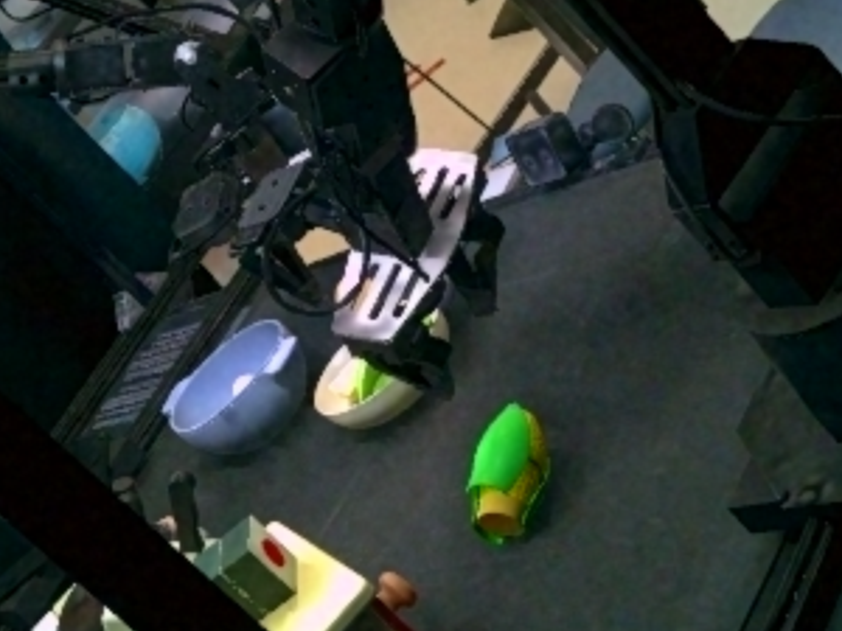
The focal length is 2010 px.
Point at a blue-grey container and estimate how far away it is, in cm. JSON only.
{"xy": [256, 419], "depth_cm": 154.3}
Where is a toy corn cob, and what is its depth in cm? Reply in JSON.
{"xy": [492, 517], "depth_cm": 119.0}
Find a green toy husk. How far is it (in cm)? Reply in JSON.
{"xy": [498, 466], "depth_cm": 119.2}
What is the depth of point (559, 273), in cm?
142.2
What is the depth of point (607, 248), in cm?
139.7
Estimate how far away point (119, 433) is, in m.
1.843
